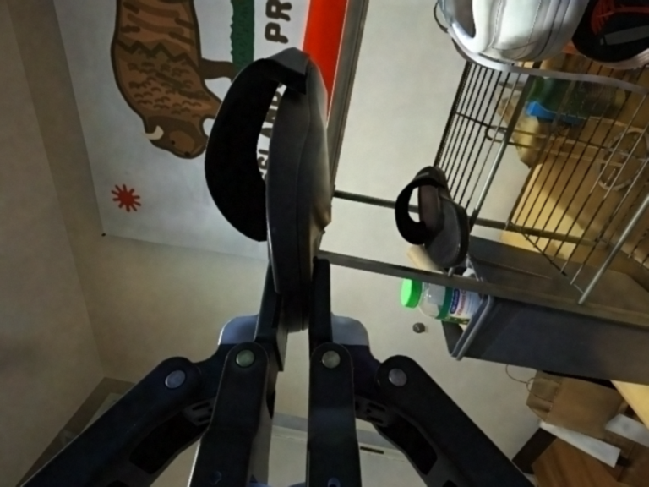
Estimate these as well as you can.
Give the depth of the shoe rack at pixel <440, 278> relative to the camera.
(a) 1.9 inches
(b) 4.1 inches
(c) 8.9 inches
(d) 19.0 inches
Answer:
(d)
distance camera the black slide at pixel <231, 151>
(a) 15.4 inches
(b) 10.2 inches
Answer:
(b)
Checking: how far is the black slide at pixel <231, 151> from the shoe rack at pixel <440, 278>?
(a) 22.8 inches
(b) 13.9 inches
Answer:
(b)
distance camera the spot at pixel <615, 112>
(a) 30.1 inches
(b) 51.7 inches
(c) 88.8 inches
(d) 152.6 inches
Answer:
(a)
How far away does the spot at pixel <232, 426> sit from the point where this was shot?
(a) 6.6 inches
(b) 14.1 inches
(c) 3.1 inches
(d) 30.1 inches
Answer:
(c)
Between the spot at pixel <16, 188> and the spot at pixel <600, 344>, which is nearer the lens?
(a) the spot at pixel <16, 188>
(b) the spot at pixel <600, 344>
Answer:
(b)
Determine whether the spot at pixel <267, 206> is located at a distance greater than 7 inches from the camera.
(a) Yes
(b) No
Answer:
(b)
